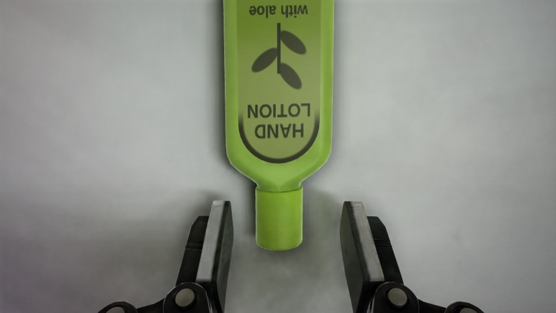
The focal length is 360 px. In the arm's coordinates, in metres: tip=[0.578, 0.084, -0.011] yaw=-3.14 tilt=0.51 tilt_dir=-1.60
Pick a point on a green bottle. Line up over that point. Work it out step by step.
Green bottle: pixel (283, 92)
Where the gripper would land: (286, 205)
Error right in the image ≈ -0.002 m
Error up in the image ≈ 0.047 m
Image right, in the arm's axes = (cos(yaw), sin(yaw)) = (cos(-3.14), sin(-3.14)) = (-1.000, -0.002)
Image up, in the arm's axes = (-sin(yaw), cos(yaw)) = (0.002, -1.000)
Move = error right · image right + error up · image up = -0.002 · (-1.000, -0.002) + 0.047 · (0.002, -1.000) = (0.002, -0.047) m
Goal = tip + move = (0.578, 0.084) + (0.002, -0.047) = (0.580, 0.037) m
Length of the move = √(0.002² + (-0.047)²) = 0.047 m
Lined up before the move (within 0.02 m)? 0.047 ≥ 0.02, so no
